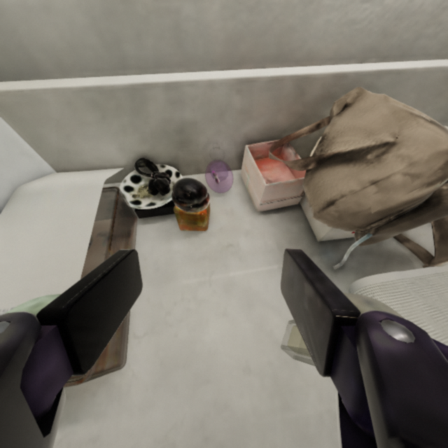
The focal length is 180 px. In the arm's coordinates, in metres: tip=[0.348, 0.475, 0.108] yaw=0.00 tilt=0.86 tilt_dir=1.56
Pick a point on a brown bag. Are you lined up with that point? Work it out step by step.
Brown bag: at (392, 178)
Where the gripper would land if lowered straight down: (217, 307)
Error right in the picture ≈ 0.151 m
Error up in the picture ≈ 0.085 m
Picture right, in the arm's axes = (cos(yaw), sin(yaw)) = (cos(0.00), sin(0.00)) = (1.000, 0.000)
Picture up, in the arm's axes = (-sin(yaw), cos(yaw)) = (0.000, 1.000)
Move = error right * picture right + error up * picture up = 0.151 * (1.000, 0.000) + 0.085 * (0.000, 1.000) = (0.151, 0.085) m
Goal = tip + move = (0.348, 0.475) + (0.151, 0.085) = (0.499, 0.560) m
Distance to move = sqrt(0.151^2 + 0.085^2) = 0.173 m
Lined up (within 0.02 m)? 0.173 >= 0.02, so no
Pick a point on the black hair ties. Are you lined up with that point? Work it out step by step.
Black hair ties: at (160, 183)
Where the gripper would land if lowered straight down: (217, 307)
Error right in the picture ≈ -0.086 m
Error up in the picture ≈ 0.159 m
Picture right, in the arm's axes = (cos(yaw), sin(yaw)) = (cos(0.00), sin(0.00)) = (1.000, 0.000)
Picture up, in the arm's axes = (-sin(yaw), cos(yaw)) = (0.000, 1.000)
Move = error right * picture right + error up * picture up = -0.086 * (1.000, 0.000) + 0.159 * (0.000, 1.000) = (-0.086, 0.159) m
Goal = tip + move = (0.348, 0.475) + (-0.086, 0.159) = (0.262, 0.634) m
Distance to move = sqrt((-0.086)^2 + 0.159^2) = 0.181 m
Lined up (within 0.02 m)? 0.181 >= 0.02, so no
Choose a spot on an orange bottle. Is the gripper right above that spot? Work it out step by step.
Orange bottle: at (183, 218)
Where the gripper would land if lowered straight down: (217, 307)
Error right in the picture ≈ -0.050 m
Error up in the picture ≈ 0.112 m
Picture right, in the arm's axes = (cos(yaw), sin(yaw)) = (cos(0.00), sin(0.00)) = (1.000, 0.000)
Picture up, in the arm's axes = (-sin(yaw), cos(yaw)) = (0.000, 1.000)
Move = error right * picture right + error up * picture up = -0.050 * (1.000, 0.000) + 0.112 * (0.000, 1.000) = (-0.050, 0.112) m
Goal = tip + move = (0.348, 0.475) + (-0.050, 0.112) = (0.298, 0.587) m
Distance to move = sqrt((-0.050)^2 + 0.112^2) = 0.123 m
Lined up (within 0.02 m)? 0.123 >= 0.02, so no
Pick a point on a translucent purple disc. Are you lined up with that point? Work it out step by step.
Translucent purple disc: at (219, 171)
Where the gripper would land if lowered straight down: (217, 307)
Error right in the picture ≈ 0.000 m
Error up in the picture ≈ 0.203 m
Picture right, in the arm's axes = (cos(yaw), sin(yaw)) = (cos(0.00), sin(0.00)) = (1.000, 0.000)
Picture up, in the arm's axes = (-sin(yaw), cos(yaw)) = (0.000, 1.000)
Move = error right * picture right + error up * picture up = 0.000 * (1.000, 0.000) + 0.203 * (0.000, 1.000) = (0.000, 0.203) m
Goal = tip + move = (0.348, 0.475) + (0.000, 0.203) = (0.348, 0.678) m
Distance to move = sqrt(0.000^2 + 0.203^2) = 0.203 m
Lined up (within 0.02 m)? 0.203 >= 0.02, so no
